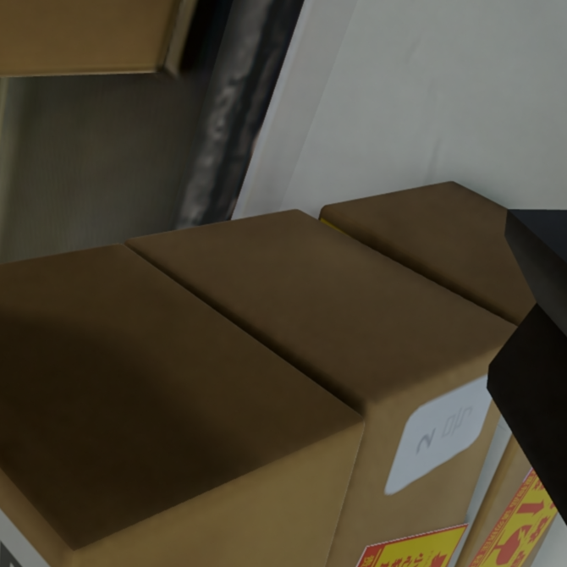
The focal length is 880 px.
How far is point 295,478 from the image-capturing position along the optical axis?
0.491 feet

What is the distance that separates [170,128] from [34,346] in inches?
7.31

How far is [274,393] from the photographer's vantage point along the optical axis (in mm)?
160

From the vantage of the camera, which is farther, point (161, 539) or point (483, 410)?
point (483, 410)

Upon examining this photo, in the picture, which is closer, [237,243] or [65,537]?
[65,537]

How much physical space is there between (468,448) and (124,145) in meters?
0.204

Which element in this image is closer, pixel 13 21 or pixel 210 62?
pixel 13 21

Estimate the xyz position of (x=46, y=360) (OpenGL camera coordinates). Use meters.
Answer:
(-0.042, -0.014, -0.155)

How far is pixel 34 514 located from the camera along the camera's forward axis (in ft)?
0.401

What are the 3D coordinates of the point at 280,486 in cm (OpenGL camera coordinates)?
(-0.1, -3.4, -14.7)

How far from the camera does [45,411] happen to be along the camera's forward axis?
0.141 meters

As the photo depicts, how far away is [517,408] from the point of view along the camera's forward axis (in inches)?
3.57

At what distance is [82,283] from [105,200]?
0.193m

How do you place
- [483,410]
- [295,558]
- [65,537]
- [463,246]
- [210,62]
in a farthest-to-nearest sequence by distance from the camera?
1. [210,62]
2. [463,246]
3. [483,410]
4. [295,558]
5. [65,537]

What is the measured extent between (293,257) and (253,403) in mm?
67

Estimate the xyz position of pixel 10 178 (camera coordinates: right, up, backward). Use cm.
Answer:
(-13.2, 5.1, -42.4)

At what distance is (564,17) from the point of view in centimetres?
25.4

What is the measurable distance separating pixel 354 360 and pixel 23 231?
0.290 metres

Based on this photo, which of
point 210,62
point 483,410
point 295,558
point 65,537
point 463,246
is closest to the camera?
point 65,537

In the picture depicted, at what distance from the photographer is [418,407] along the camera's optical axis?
0.580ft

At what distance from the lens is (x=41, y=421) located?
139mm

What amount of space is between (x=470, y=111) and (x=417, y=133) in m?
0.022

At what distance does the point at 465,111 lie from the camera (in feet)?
0.925
